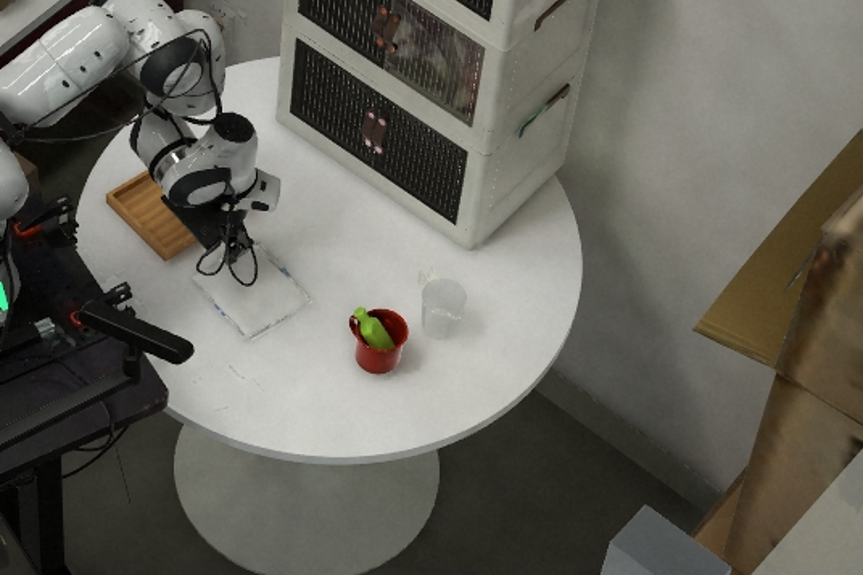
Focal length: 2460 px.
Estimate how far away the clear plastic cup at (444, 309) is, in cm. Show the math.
Real span ≈ 10.4 cm
Edges: (441, 277), (447, 336)
Span in pixels = √((447 − 441)² + (336 − 277)²) = 59 px
Depth = focal length × real span ÷ span in pixels = 2460 × 10.4 ÷ 59 = 433.6 cm
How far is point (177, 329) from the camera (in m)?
4.278
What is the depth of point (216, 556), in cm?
487.0
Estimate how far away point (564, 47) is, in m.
4.266
